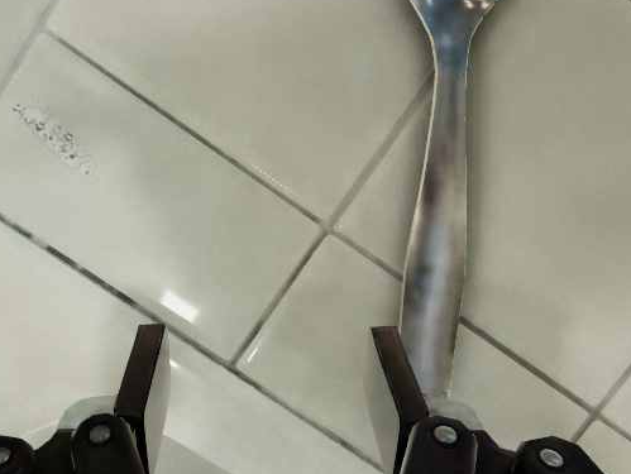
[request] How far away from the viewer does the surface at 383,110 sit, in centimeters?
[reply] About 20.9 cm.
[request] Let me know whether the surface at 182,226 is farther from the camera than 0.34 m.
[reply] No.
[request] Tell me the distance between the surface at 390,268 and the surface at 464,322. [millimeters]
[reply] About 31 mm.
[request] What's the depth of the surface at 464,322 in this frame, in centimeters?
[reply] About 21.7 cm.
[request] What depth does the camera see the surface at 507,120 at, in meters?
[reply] About 0.213 m.
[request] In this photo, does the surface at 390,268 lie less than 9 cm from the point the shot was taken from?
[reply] No.
